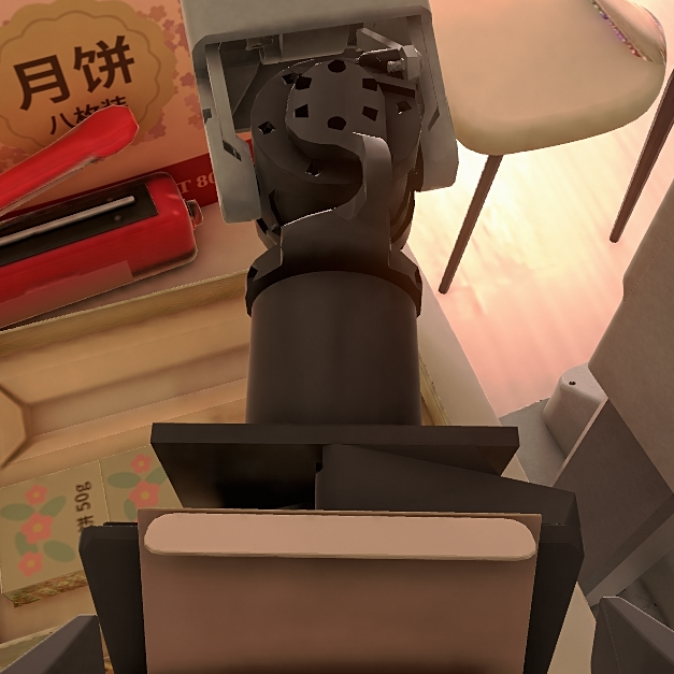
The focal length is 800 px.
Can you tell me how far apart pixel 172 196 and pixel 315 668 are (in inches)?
25.96

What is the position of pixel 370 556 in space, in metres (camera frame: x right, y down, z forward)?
(0.007, 0.043, 0.157)

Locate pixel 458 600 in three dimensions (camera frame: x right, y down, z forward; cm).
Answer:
(2.7, 5.8, 17.7)

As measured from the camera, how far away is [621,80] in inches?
56.55

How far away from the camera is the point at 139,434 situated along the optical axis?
706 mm

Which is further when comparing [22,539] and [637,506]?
[637,506]

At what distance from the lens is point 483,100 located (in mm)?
1406

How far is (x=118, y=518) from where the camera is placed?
2.097 ft

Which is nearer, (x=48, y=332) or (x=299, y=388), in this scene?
(x=299, y=388)

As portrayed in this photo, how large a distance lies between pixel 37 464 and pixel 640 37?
4.419ft

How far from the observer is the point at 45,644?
0.347 feet

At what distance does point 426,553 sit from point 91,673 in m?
0.068

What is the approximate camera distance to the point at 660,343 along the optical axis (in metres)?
0.624

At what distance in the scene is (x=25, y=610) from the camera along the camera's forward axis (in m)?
0.628

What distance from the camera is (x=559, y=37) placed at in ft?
4.917

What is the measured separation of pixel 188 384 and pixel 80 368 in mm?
102

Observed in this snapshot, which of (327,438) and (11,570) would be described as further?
(11,570)
